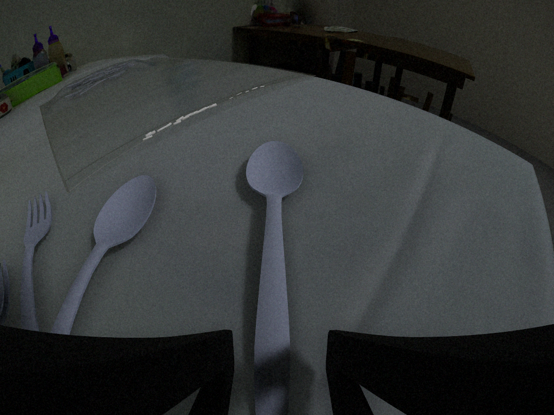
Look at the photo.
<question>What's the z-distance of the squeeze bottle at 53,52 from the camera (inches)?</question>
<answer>about 20.3 inches</answer>
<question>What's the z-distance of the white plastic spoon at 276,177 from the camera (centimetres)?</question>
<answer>about 14.5 centimetres</answer>
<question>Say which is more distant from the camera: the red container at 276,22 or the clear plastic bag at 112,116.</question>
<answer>the red container</answer>
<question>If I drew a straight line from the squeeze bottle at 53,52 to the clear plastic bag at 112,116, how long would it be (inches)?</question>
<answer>about 30.3 inches</answer>
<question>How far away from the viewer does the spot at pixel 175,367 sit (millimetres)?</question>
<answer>about 30 millimetres</answer>
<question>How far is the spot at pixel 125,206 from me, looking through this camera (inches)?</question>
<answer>about 4.9 inches</answer>
